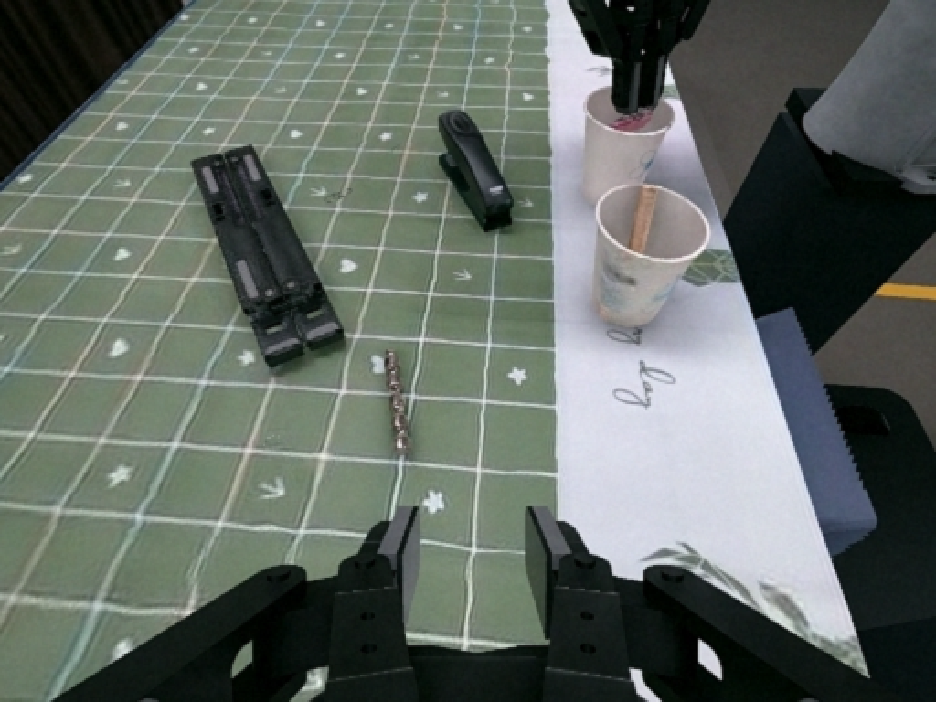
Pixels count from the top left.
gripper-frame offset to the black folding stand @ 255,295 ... left 163mm / up 93mm / forward 222mm
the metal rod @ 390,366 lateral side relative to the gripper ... left
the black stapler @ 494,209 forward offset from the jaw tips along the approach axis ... 272mm
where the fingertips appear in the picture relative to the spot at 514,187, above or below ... below
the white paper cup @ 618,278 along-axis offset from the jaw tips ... 184mm
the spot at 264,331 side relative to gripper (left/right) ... left
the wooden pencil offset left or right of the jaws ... right 122mm
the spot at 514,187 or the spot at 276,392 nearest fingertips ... the spot at 276,392
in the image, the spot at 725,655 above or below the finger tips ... below
